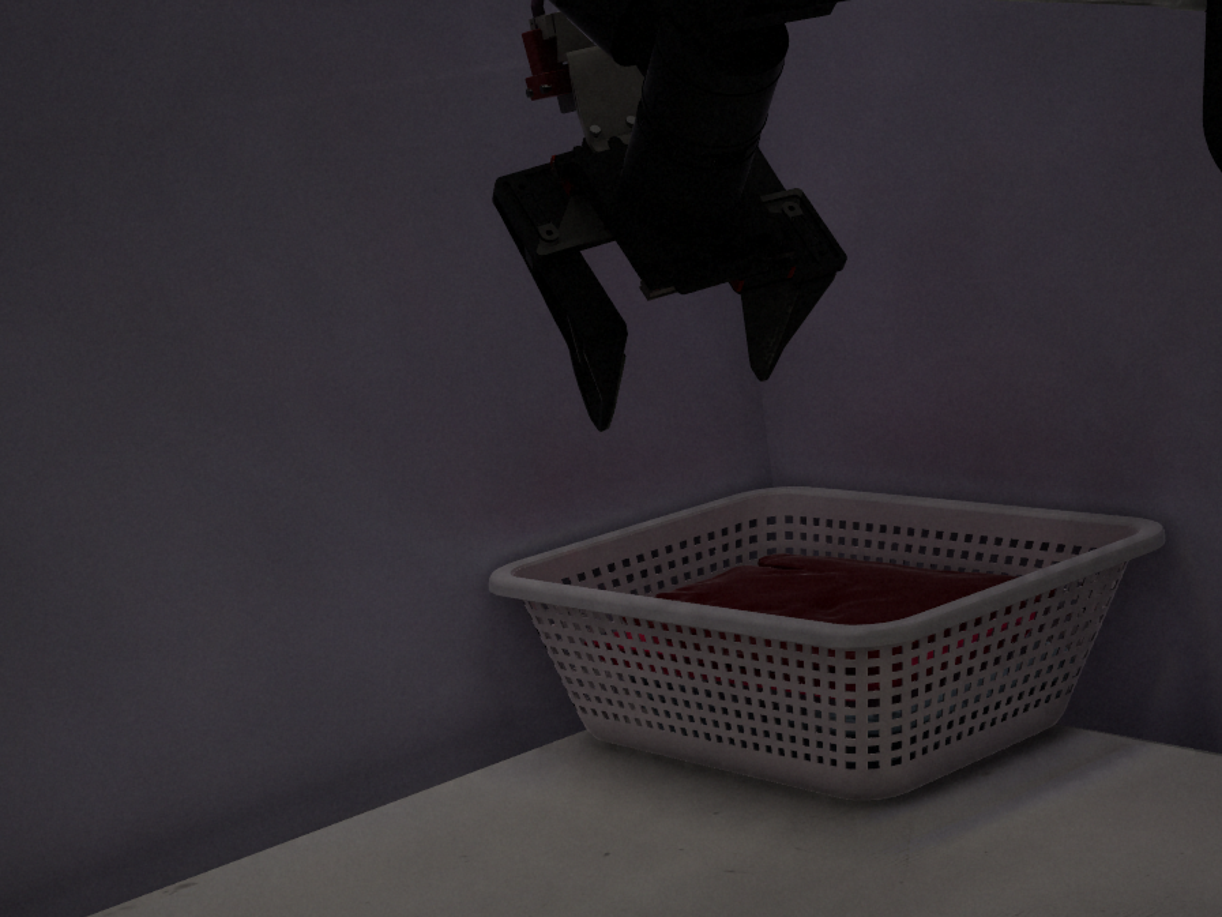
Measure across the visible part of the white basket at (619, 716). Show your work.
Physical span ≈ 33.3 cm
Edge pixels: (530, 615), (1083, 666)
Apparent span = √((1083 − 530)² + (666 − 615)²) = 555 px
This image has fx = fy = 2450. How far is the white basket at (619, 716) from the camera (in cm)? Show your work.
Depth = focal length × physical span ÷ apparent span = 2450 × 33.3 ÷ 555 = 147.0 cm
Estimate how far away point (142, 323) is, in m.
1.361
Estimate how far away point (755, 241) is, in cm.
114.0
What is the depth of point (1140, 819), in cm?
127.5
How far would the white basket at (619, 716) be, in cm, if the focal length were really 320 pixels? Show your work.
Depth = focal length × physical span ÷ apparent span = 320 × 33.3 ÷ 555 = 19.2 cm
